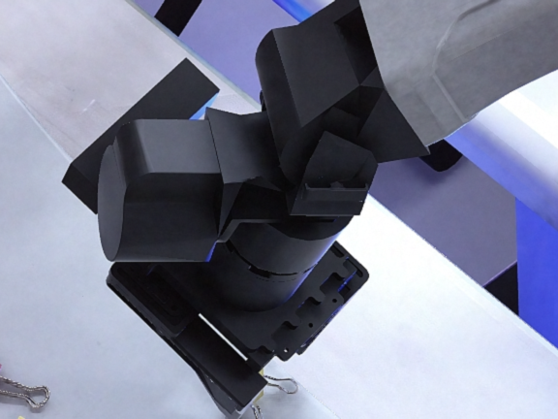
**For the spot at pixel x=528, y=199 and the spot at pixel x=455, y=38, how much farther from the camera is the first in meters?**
0.47

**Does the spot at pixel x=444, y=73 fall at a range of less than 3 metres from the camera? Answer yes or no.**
Yes

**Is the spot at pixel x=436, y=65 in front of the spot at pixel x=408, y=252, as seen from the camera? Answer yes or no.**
Yes

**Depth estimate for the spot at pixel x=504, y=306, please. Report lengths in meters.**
1.60

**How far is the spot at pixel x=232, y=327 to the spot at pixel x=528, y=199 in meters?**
0.37

